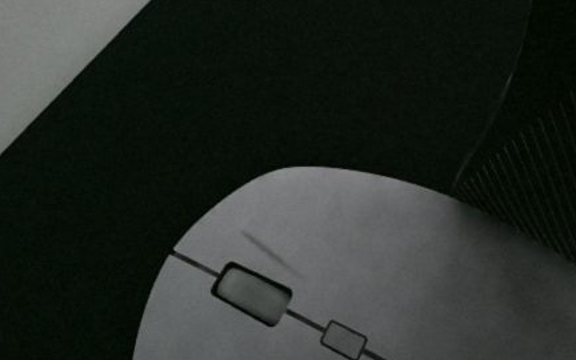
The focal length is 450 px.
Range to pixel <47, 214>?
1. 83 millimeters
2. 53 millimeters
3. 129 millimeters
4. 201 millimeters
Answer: 3. 129 millimeters
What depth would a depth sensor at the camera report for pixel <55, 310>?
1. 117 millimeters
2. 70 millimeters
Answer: 1. 117 millimeters
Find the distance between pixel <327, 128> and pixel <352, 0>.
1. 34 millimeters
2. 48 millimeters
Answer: 2. 48 millimeters
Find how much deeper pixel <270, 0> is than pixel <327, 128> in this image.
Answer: 25 millimeters.
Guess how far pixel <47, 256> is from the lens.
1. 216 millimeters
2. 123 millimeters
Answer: 2. 123 millimeters
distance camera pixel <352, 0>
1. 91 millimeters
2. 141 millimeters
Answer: 2. 141 millimeters
